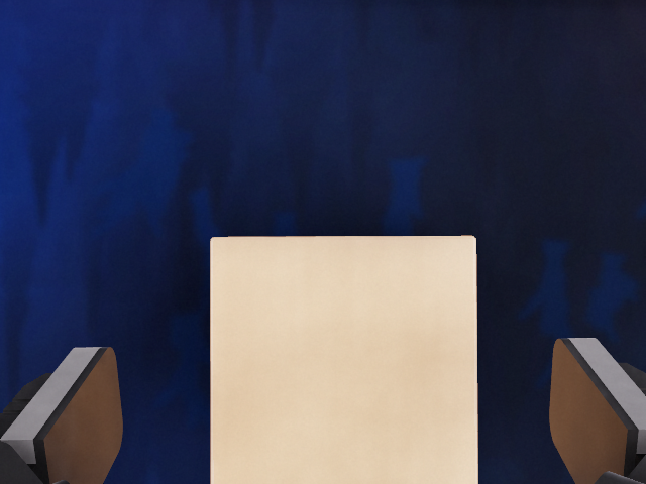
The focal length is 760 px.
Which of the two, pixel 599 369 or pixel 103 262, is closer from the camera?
pixel 599 369

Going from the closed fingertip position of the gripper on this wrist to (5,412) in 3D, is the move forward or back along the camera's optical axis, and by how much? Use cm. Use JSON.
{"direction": "back", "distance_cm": 2.6}

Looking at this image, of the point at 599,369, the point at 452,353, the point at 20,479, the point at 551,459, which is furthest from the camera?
the point at 551,459

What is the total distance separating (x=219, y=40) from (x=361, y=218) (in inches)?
2.73

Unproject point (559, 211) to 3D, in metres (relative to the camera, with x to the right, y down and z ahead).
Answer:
(0.071, -0.009, 0.228)

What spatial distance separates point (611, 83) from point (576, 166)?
0.089ft

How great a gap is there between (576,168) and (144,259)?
13.3 cm

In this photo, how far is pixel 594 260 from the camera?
227 mm

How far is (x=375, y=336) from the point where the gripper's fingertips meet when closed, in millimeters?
18

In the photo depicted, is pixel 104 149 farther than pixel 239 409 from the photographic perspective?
Yes

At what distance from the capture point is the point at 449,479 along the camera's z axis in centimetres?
16.8

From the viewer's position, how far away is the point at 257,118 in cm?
23.0

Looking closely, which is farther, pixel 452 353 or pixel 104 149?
pixel 104 149

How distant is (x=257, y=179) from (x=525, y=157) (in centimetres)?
8.1

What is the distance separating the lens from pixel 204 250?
230mm

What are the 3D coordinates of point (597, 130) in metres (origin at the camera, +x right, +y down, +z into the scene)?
(0.082, -0.033, 0.228)

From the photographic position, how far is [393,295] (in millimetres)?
169

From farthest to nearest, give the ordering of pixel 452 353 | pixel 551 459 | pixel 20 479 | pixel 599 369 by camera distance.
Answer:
pixel 551 459 > pixel 452 353 > pixel 599 369 > pixel 20 479

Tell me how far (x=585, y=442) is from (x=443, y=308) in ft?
0.16

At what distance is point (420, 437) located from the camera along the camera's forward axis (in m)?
0.17

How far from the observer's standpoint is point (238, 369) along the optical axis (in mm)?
170

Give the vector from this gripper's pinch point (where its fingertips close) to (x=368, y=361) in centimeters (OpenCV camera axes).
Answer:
(0.8, 0.0, 1.4)

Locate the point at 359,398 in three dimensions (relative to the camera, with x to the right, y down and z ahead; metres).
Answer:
(0.008, 0.035, 0.169)

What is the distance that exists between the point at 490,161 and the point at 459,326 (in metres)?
0.08

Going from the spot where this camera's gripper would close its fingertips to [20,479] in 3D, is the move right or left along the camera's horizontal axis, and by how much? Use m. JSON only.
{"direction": "left", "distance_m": 0.042}

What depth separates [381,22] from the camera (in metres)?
0.23

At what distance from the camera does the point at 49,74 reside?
23.2 centimetres
